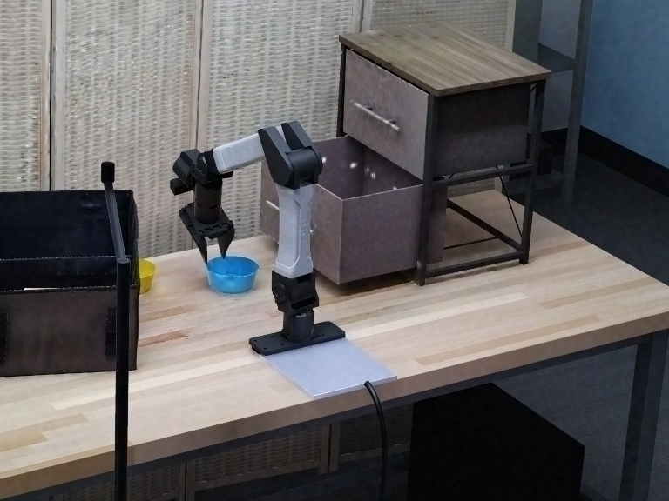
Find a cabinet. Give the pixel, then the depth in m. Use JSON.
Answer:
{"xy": [375, 222], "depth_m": 4.482}

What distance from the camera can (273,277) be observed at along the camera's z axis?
423.6cm

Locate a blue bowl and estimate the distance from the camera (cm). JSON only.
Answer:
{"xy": [228, 272], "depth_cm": 459.0}

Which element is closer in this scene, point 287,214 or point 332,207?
point 287,214

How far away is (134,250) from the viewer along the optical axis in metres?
4.186

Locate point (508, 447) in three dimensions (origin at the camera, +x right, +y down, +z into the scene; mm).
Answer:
(390, 443, 4640)

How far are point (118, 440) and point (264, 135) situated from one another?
2.841ft

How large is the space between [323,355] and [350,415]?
5.34 inches

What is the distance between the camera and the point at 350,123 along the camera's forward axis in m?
4.732

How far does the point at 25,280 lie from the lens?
13.777 ft

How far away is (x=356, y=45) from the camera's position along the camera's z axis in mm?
4646

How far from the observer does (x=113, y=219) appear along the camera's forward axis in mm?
3505

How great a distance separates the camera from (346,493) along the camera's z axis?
5.291 metres

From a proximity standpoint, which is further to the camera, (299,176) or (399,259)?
(399,259)

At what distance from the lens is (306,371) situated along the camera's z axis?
13.619 ft

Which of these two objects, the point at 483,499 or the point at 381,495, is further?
the point at 483,499

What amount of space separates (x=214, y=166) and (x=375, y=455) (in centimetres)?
134.2

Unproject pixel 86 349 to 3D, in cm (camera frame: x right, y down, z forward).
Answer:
(-49.1, 19.6, 409.8)

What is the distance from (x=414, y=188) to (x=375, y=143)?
7.92 inches
